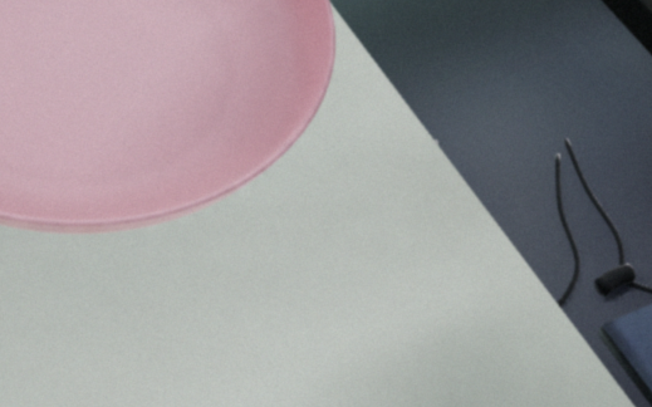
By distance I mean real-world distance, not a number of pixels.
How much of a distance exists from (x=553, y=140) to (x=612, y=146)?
0.073 m

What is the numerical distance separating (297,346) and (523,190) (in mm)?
1116

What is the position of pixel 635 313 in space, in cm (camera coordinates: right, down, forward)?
(19.5, 6.9, 102.0)

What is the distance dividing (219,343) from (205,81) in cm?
20.8

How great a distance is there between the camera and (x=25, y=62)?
24.22 inches

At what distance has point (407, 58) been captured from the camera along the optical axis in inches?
78.64

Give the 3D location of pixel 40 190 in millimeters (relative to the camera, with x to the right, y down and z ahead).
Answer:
(-102, -5, 578)

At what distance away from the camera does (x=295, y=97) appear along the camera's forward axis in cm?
61.1

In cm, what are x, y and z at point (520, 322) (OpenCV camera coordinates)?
(9.9, 6.1, 82.4)

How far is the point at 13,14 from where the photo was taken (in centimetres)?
62.9

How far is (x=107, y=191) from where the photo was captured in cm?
58.2

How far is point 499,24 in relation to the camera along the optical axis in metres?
2.057

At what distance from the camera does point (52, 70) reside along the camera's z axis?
0.614 meters

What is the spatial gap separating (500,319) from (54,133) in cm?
30.8

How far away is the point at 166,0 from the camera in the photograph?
25.38 inches

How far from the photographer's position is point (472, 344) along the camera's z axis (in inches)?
31.96
